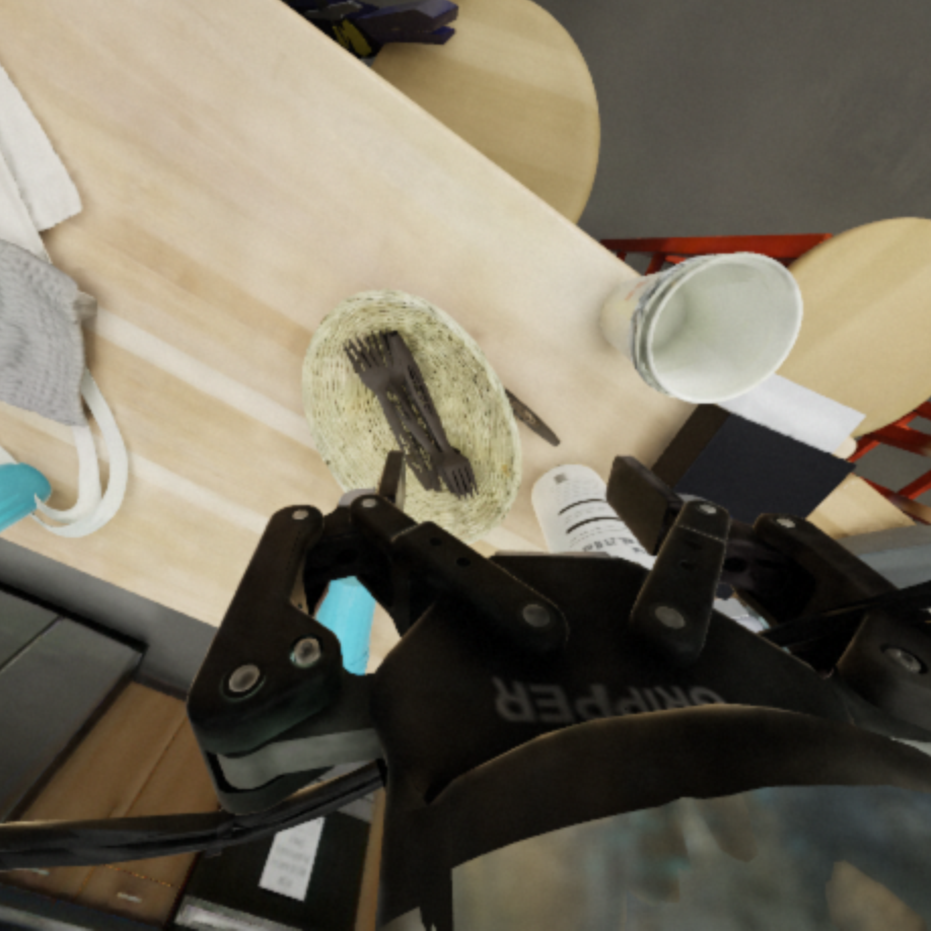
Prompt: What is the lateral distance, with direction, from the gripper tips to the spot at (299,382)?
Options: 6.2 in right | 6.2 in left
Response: 6.2 in left

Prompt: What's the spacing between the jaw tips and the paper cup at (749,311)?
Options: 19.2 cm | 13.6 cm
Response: 19.2 cm

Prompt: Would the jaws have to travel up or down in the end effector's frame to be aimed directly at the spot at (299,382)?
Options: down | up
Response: down

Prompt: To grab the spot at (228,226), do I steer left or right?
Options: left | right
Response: left

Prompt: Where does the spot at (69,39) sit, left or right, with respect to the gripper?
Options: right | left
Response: left

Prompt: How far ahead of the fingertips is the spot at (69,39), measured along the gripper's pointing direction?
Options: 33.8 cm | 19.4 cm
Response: 19.4 cm

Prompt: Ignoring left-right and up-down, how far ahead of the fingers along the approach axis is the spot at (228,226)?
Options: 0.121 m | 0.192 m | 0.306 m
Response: 0.192 m

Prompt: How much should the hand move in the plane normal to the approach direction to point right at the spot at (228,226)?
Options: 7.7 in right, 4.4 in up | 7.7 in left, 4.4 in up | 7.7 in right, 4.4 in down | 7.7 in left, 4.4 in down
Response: 7.7 in left, 4.4 in up

